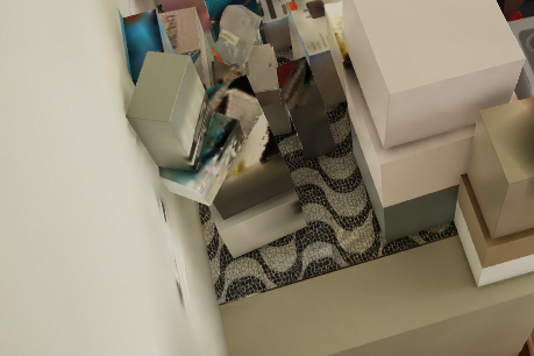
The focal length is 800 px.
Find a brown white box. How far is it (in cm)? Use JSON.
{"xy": [531, 241], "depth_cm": 120.3}
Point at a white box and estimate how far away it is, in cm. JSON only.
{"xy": [458, 59], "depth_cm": 102.1}
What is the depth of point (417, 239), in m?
1.397
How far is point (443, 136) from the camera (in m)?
1.132
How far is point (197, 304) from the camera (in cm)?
115.9
